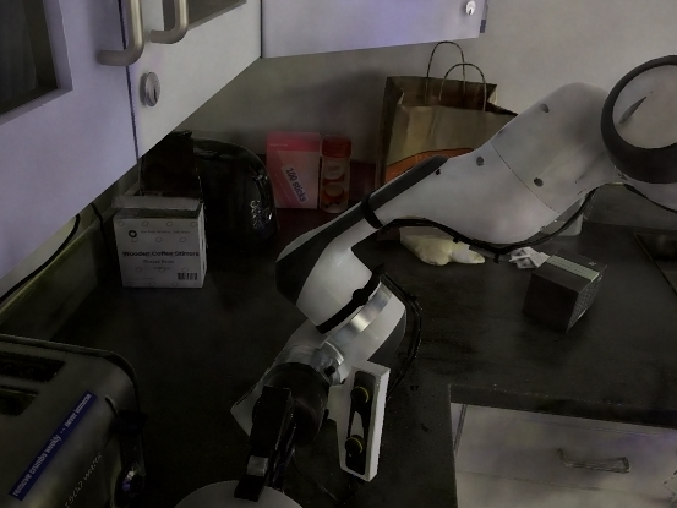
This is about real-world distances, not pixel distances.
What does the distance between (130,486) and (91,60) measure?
19.64 inches

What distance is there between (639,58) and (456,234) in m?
0.870

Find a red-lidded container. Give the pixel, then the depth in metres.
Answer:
(334, 152), 1.335 metres

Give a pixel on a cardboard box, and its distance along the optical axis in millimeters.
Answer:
[579, 287], 1018 millimeters

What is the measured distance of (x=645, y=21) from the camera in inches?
48.82

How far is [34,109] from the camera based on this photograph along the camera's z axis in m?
0.283

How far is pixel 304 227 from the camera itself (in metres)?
1.342

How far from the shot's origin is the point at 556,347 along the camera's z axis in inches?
39.83

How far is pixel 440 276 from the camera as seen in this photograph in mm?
1190

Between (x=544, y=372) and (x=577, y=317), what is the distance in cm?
17.3

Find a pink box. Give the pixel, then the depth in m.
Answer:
[294, 162], 1.364 m

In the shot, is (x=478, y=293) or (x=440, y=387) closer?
(x=440, y=387)

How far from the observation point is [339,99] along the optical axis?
138.4cm

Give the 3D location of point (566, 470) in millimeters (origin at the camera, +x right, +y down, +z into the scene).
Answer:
(379, 361, 1008)

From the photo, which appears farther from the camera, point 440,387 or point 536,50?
point 536,50

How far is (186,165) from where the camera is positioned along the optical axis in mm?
1067

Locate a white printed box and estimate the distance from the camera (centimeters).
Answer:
(176, 246), 106.1 centimeters

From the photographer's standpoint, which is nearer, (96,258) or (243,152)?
(96,258)

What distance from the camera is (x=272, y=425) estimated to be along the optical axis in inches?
21.86

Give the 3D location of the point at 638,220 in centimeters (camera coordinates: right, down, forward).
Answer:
(70.9, -7.8, 143.0)

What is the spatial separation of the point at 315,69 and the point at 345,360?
833 millimetres
